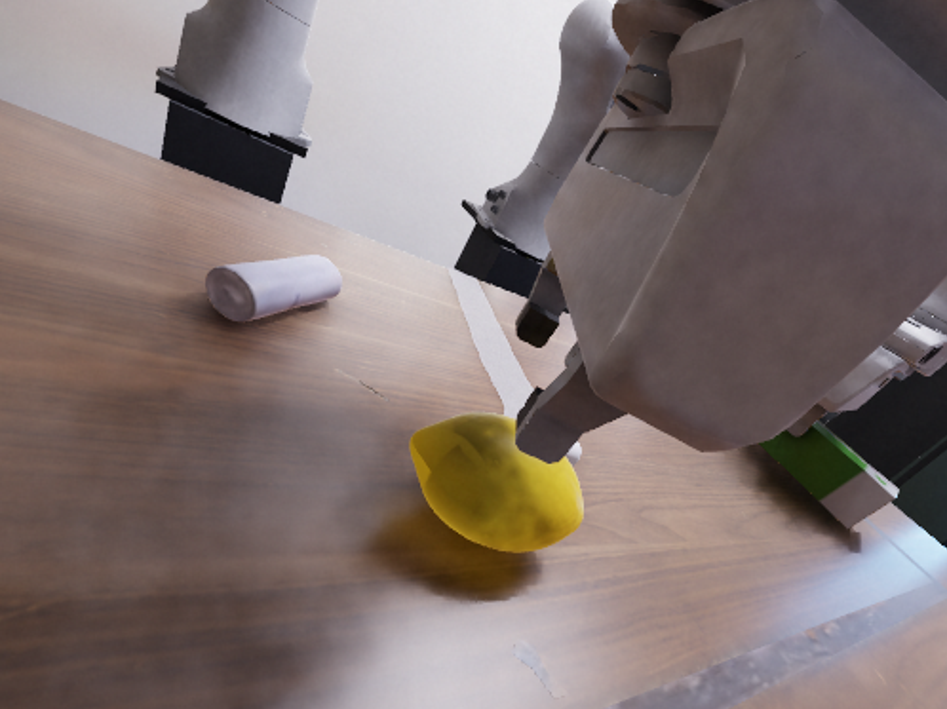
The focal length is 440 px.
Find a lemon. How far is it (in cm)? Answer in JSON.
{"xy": [537, 510], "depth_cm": 18.7}
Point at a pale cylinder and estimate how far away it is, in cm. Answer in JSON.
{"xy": [299, 274], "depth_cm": 28.3}
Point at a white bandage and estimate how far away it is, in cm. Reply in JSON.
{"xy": [508, 392], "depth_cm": 35.8}
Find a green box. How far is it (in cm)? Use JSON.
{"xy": [822, 459], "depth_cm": 48.7}
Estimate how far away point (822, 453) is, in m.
0.487
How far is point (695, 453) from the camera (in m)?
0.460
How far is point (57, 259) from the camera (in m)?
0.227
